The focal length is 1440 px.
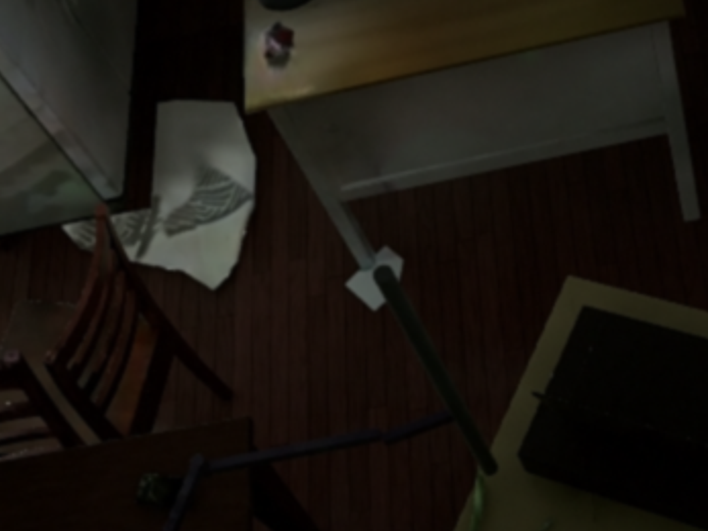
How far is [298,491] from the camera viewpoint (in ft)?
12.886

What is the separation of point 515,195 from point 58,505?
1.692m

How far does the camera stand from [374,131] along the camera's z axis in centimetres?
364.7

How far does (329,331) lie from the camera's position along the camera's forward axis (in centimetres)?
417.3

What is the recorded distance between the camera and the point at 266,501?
3281 millimetres

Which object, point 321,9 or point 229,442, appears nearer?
point 229,442

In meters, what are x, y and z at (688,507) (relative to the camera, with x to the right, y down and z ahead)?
(0.631, 0.456, 2.671)

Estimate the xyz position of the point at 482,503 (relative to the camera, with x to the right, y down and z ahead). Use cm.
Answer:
(25.9, 48.0, 288.3)

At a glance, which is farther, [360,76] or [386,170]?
[386,170]

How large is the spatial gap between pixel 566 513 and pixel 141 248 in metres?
2.061

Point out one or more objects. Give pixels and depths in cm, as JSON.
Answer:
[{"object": "flat irregular sheet", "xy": [194, 242], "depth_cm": 445.4}]

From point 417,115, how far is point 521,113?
10.34 inches

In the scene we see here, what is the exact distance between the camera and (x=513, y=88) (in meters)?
3.531

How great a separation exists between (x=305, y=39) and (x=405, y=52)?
0.269 m

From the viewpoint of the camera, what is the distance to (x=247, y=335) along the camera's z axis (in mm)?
4250

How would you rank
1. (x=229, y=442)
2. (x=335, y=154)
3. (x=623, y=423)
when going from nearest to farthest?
(x=623, y=423)
(x=229, y=442)
(x=335, y=154)

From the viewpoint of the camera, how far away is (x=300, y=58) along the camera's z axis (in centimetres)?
351.0

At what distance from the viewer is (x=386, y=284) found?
2.282m
